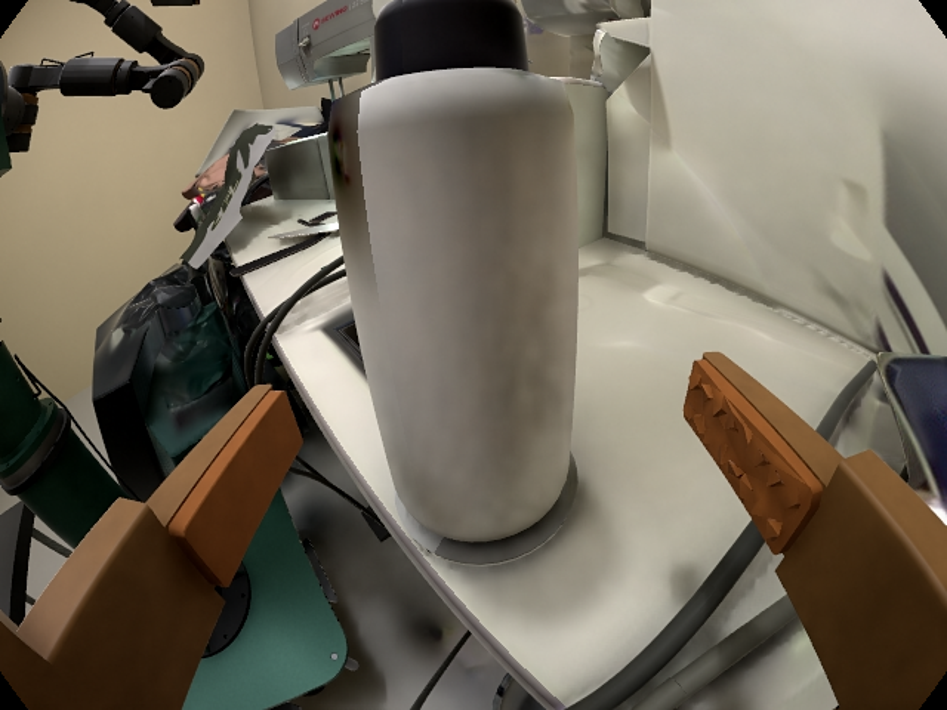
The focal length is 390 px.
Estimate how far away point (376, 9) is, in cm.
29.7
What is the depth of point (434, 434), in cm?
7.2
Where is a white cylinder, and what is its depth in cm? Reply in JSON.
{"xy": [477, 240], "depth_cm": 5.2}
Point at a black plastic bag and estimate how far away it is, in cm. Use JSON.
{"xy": [132, 318], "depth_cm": 67.4}
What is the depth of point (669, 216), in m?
0.211
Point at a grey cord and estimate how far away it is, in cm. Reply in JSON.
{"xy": [684, 685], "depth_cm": 4.8}
